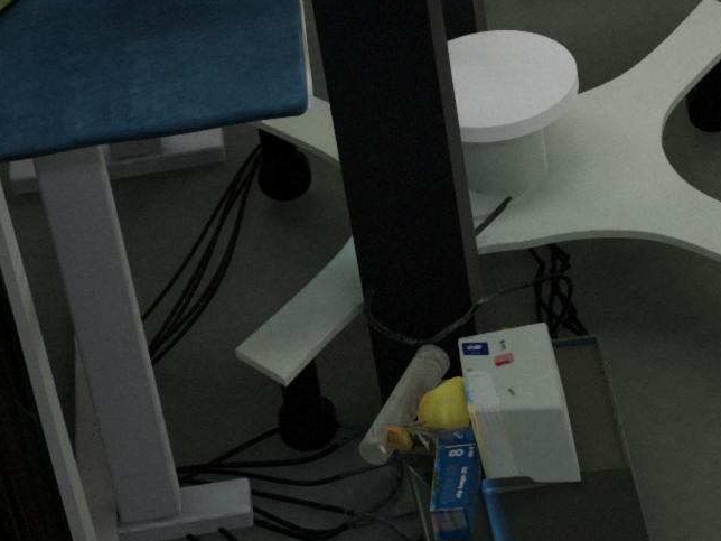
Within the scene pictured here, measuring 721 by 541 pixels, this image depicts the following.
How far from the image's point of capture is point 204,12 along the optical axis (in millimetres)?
3784

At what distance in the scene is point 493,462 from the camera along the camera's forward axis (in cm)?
386.1

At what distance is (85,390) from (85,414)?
55mm

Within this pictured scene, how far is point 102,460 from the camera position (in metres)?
4.223

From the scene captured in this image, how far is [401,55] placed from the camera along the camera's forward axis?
3.895 metres

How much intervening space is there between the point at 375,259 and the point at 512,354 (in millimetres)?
266

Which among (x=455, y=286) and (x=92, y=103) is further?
(x=455, y=286)

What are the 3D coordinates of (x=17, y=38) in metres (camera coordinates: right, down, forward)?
(-0.412, -0.278, 3.796)

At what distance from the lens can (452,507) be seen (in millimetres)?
3781

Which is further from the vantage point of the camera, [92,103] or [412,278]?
[412,278]

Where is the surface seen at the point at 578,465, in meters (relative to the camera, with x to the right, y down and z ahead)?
(0.266, 0.238, 3.863)

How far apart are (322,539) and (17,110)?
2.479 feet

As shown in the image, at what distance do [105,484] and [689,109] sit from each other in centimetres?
109.0

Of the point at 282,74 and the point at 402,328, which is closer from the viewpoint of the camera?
the point at 282,74

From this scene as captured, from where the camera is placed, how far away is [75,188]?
149.75 inches

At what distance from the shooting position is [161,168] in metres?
4.813

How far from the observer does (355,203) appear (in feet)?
13.236
